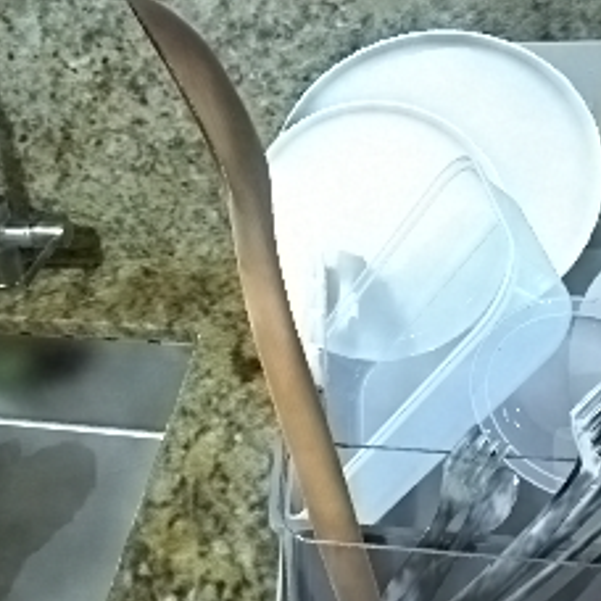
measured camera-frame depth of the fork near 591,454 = 253 mm
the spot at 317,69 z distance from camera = 552 mm
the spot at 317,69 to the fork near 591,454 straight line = 430 mm
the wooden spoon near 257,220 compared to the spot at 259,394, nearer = The wooden spoon near 257,220
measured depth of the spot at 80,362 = 643 mm
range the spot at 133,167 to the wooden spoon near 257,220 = 475 mm
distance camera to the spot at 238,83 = 565 mm
